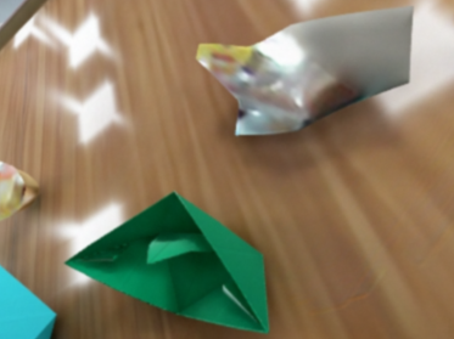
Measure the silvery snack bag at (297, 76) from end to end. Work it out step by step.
True size ≈ 12.5 cm
Opposite edges: (230, 91), (411, 52)
Size in pixels = √((411 - 230)² + (91 - 52)²) = 185 px
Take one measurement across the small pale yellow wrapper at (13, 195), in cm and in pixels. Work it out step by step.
True size ≈ 6.2 cm
Opposite edges: (8, 215), (20, 170)
Size in pixels = √((20 - 8)² + (215 - 170)²) = 47 px
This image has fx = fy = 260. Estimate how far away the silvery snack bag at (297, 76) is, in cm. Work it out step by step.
Depth = focal length × true size / size in pixels = 260 × 12.5 / 185 = 17.6 cm
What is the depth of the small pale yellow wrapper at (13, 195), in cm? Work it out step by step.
Depth = focal length × true size / size in pixels = 260 × 6.2 / 47 = 34.3 cm
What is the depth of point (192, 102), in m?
0.285
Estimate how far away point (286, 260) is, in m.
0.193
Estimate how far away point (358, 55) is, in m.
0.167
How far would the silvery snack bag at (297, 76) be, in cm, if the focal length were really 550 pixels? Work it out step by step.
Depth = focal length × true size / size in pixels = 550 × 12.5 / 185 = 37.2 cm
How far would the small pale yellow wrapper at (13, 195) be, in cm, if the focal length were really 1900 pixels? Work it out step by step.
Depth = focal length × true size / size in pixels = 1900 × 6.2 / 47 = 250.6 cm
